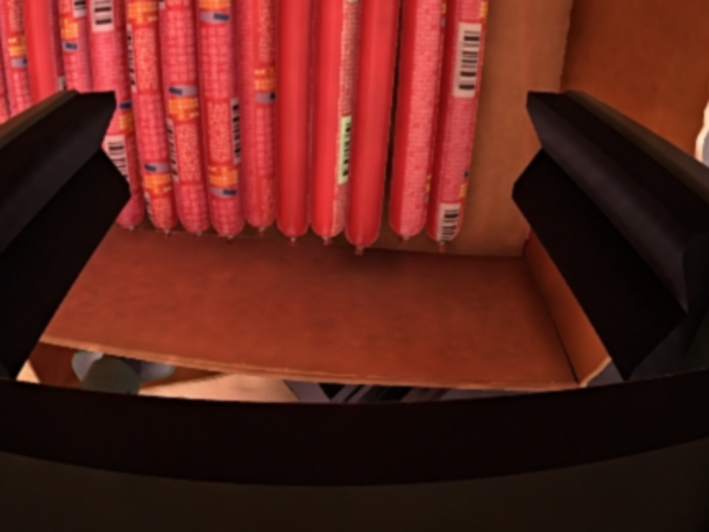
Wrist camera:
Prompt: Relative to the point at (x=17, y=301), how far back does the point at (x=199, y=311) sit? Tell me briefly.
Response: Close to 0.156m.

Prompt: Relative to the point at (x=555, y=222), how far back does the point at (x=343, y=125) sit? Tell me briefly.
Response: Close to 0.134m.

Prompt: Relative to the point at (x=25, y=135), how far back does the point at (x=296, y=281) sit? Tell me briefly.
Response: Close to 0.173m.

